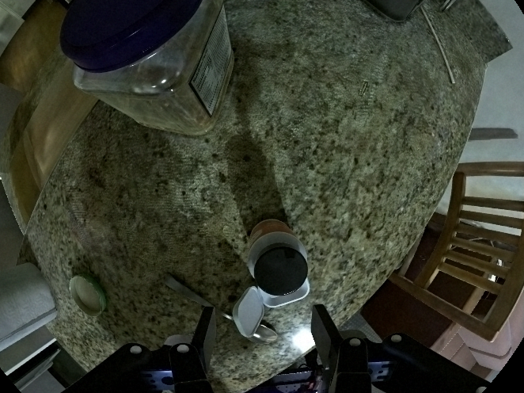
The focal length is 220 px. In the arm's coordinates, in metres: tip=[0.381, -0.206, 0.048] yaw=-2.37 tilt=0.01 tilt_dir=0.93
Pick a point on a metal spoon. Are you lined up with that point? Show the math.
Metal spoon: pixel (177, 284)
Going straight down, the gripper lands at: (261, 282)
Error right in the picture ≈ -0.103 m
Error up in the picture ≈ -0.047 m
Picture right, in the arm's axes = (cos(yaw), sin(yaw)) = (cos(-2.37), sin(-2.37)) = (-0.717, -0.697)
Picture up, in the arm's axes = (-sin(yaw), cos(yaw)) = (0.697, -0.717)
Move = error right × picture right + error up × picture up = -0.103 × (-0.717, -0.697) + (-0.047) × (0.697, -0.717) = (0.041, 0.105) m
New position = tip + move = (0.381, -0.206) + (0.041, 0.105) = (0.422, -0.101) m
Distance to move = √(0.041² + 0.105²) = 0.113 m
Lined up (within 0.02 m)? 0.113 ≥ 0.02, so no
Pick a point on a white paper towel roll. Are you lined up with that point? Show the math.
White paper towel roll: pixel (38, 299)
Going straight down, the gripper lands at: (261, 282)
Error right in the picture ≈ -0.394 m
Error up in the picture ≈ -0.136 m
Picture right, in the arm's axes = (cos(yaw), sin(yaw)) = (cos(-2.37), sin(-2.37)) = (-0.717, -0.697)
Picture up, in the arm's axes = (-sin(yaw), cos(yaw)) = (0.697, -0.717)
Move = error right × picture right + error up × picture up = -0.394 × (-0.717, -0.697) + (-0.136) × (0.697, -0.717) = (0.188, 0.372) m
New position = tip + move = (0.381, -0.206) + (0.188, 0.372) = (0.569, 0.166) m
Distance to move = √(0.188² + 0.372²) = 0.417 m
Lined up (within 0.02 m)? 0.417 ≥ 0.02, so no
